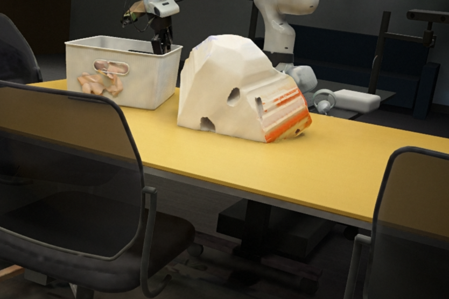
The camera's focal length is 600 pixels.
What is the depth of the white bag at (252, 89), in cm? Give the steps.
Physical span ~ 34.7 cm
Edges: (180, 75), (305, 99)
Span in the image = sqrt((305 - 180)**2 + (99 - 75)**2) = 127 px
Depth = focal length * physical span / span in the image = 600 * 34.7 / 127 = 163.9 cm
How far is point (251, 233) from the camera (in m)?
2.40
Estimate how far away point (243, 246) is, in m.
2.43
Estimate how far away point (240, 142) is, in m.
1.47
